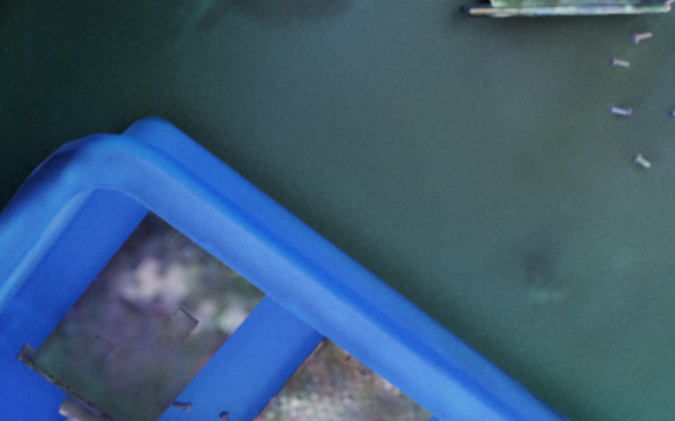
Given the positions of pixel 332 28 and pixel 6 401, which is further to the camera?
pixel 6 401

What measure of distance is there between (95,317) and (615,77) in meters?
0.137

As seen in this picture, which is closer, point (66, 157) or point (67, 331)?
point (66, 157)

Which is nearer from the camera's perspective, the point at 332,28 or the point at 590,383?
the point at 332,28

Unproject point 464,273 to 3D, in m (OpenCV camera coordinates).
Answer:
(0.032, 0.016, 0.248)

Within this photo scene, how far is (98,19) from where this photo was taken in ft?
0.736

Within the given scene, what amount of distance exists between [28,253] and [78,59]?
0.236 ft

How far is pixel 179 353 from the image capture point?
238 mm

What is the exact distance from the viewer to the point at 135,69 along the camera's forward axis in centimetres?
22.8

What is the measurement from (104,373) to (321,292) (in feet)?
0.288

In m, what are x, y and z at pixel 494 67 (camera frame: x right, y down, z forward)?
(0.037, -0.034, 0.233)

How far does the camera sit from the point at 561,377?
259 mm

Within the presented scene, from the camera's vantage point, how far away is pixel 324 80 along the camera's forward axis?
9.11 inches

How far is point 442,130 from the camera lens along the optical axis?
0.237 meters

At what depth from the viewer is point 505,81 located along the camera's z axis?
23.4 cm

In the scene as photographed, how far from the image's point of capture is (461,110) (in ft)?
0.773

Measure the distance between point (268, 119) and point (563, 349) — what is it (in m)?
0.097
